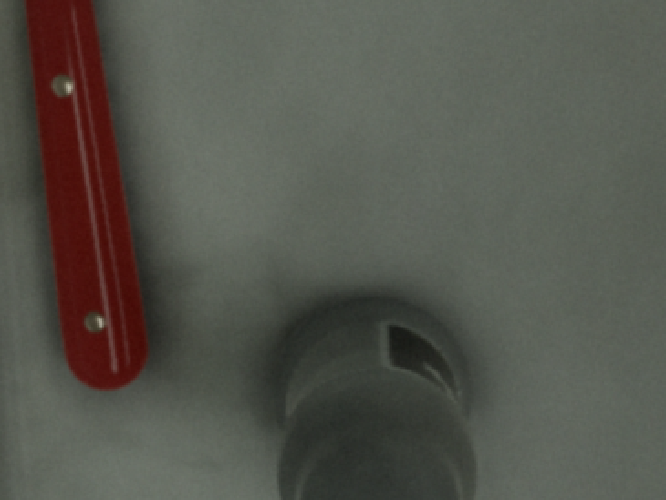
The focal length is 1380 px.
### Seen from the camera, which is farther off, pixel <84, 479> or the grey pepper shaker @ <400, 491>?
It would be pixel <84, 479>.

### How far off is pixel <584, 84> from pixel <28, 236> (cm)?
Approximately 12.3 cm.

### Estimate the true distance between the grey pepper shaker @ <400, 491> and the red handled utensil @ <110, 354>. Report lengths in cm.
Best guess: 8.4 cm.

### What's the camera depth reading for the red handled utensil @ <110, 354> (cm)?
Depth: 29.3 cm.

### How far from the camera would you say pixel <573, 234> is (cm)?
Around 29.9 cm.

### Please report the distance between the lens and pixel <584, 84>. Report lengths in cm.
Approximately 29.2 cm.

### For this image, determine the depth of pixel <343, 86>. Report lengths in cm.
Around 29.2 cm.

